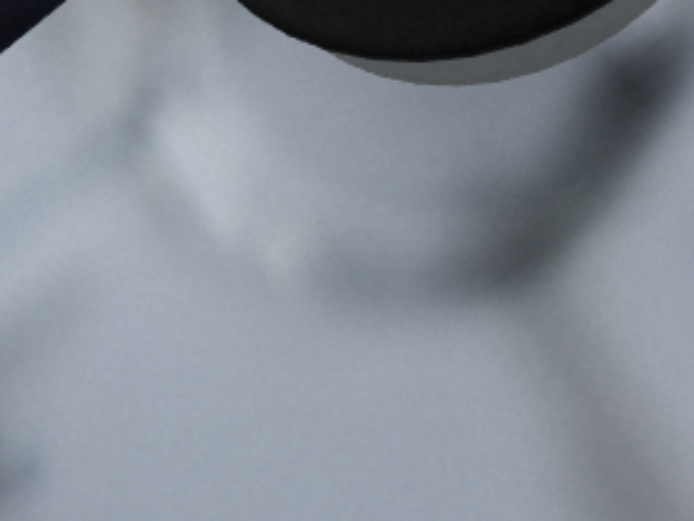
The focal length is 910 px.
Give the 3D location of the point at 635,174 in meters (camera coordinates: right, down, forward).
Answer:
(0.028, -0.009, 0.097)

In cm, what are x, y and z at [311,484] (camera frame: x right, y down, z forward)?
(-0.4, 2.4, 10.4)

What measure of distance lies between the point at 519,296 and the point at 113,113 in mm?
55

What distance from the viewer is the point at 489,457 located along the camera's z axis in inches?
3.90

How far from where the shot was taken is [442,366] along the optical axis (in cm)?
10.1

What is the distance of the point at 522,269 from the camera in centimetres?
9.9

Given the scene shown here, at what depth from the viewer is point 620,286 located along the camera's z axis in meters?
0.097

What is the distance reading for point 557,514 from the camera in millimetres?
97

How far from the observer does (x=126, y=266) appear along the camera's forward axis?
0.112 meters

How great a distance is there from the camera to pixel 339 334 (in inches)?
4.10

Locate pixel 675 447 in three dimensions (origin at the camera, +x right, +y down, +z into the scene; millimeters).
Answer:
(30, 17, 95)

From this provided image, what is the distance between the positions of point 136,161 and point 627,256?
58 mm

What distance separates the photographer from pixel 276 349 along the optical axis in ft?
0.348

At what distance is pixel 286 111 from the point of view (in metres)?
0.108
